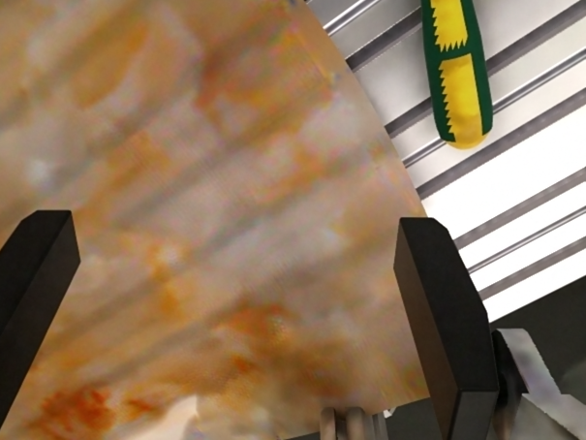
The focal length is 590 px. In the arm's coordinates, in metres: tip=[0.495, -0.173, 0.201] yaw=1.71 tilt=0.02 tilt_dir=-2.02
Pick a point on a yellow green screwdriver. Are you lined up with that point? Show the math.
Yellow green screwdriver: pixel (451, 29)
Going straight down, the gripper lands at: (262, 70)
Error right in the picture: about 0.081 m
Error up in the picture: about 0.025 m
Picture right, in the arm's axes = (cos(yaw), sin(yaw)) = (cos(1.71), sin(1.71)) = (-0.139, 0.990)
Picture up, in the arm's axes = (-sin(yaw), cos(yaw)) = (-0.990, -0.139)
Move = error right * picture right + error up * picture up = 0.081 * (-0.139, 0.990) + 0.025 * (-0.990, -0.139) = (-0.036, 0.077) m
Target = tip + move = (0.495, -0.173) + (-0.036, 0.077) = (0.459, -0.096) m
Length of the move = sqrt((-0.036)^2 + 0.077^2) = 0.085 m
Lined up (within 0.02 m)? 0.085 >= 0.02, so no
